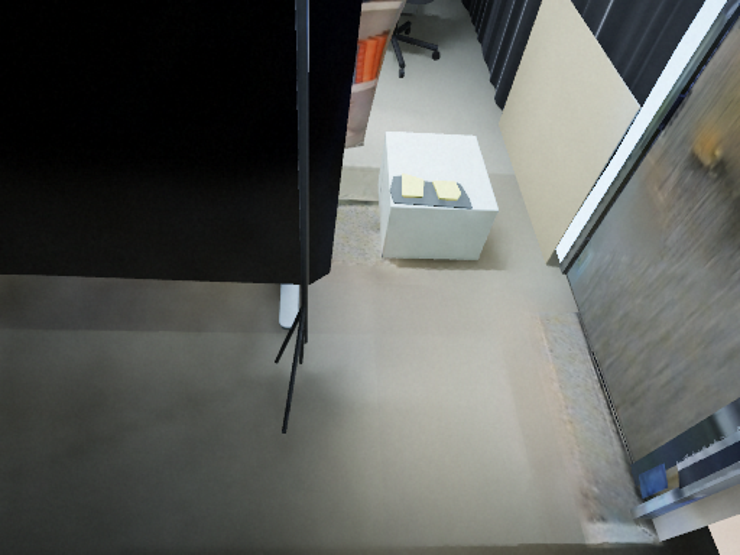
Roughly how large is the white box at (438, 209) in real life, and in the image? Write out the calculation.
True size ≈ 57.7 cm
Endpoints: (437, 258), (440, 134)
Size in the image = √((440 - 437)² + (258 - 134)²) = 124 px
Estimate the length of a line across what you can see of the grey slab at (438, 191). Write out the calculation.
True size ≈ 31.9 cm
Endpoints: (390, 188), (466, 193)
Size in the image = √((466 - 390)² + (193 - 188)²) = 76 px
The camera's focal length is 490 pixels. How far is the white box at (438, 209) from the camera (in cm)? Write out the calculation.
Distance from the camera = focal length · true size / size in the image = 490 · 57.7 / 124 = 228.0 cm
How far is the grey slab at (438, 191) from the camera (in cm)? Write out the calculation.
Distance from the camera = focal length · true size / size in the image = 490 · 31.9 / 76 = 205.7 cm
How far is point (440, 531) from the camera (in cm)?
153.3
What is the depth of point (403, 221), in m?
2.023
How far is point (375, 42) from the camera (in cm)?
110.6
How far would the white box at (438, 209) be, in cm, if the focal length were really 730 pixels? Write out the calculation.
Distance from the camera = focal length · true size / size in the image = 730 · 57.7 / 124 = 339.7 cm
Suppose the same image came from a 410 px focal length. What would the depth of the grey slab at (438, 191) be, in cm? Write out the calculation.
Distance from the camera = focal length · true size / size in the image = 410 · 31.9 / 76 = 172.1 cm
